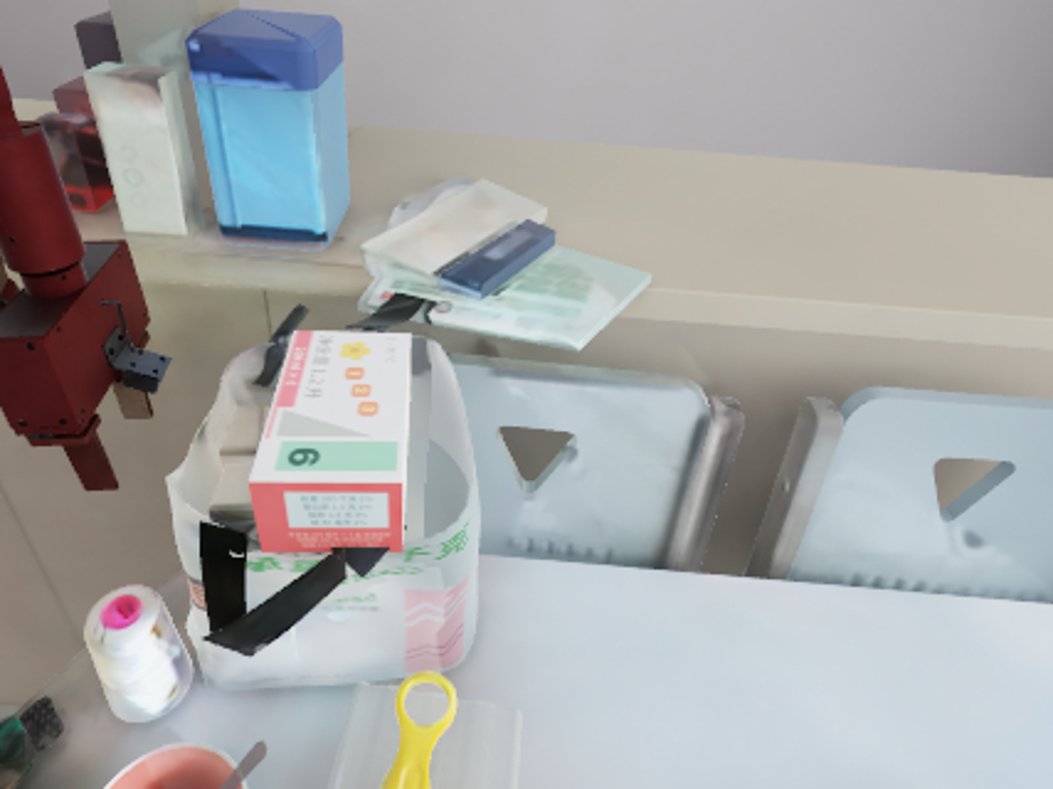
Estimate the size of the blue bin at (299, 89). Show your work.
Actual size ≈ 22.6 cm
Edges: (262, 9), (273, 248)
Apparent size = √((273 - 262)² + (248 - 9)²) = 239 px
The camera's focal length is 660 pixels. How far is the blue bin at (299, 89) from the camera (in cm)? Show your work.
Distance from the camera = focal length · actual size / apparent size = 660 · 22.6 / 239 = 62.4 cm
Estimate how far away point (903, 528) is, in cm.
70.3
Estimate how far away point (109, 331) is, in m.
0.480
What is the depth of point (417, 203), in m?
0.760
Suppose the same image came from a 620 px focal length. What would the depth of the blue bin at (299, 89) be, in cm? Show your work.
Distance from the camera = focal length · actual size / apparent size = 620 · 22.6 / 239 = 58.6 cm
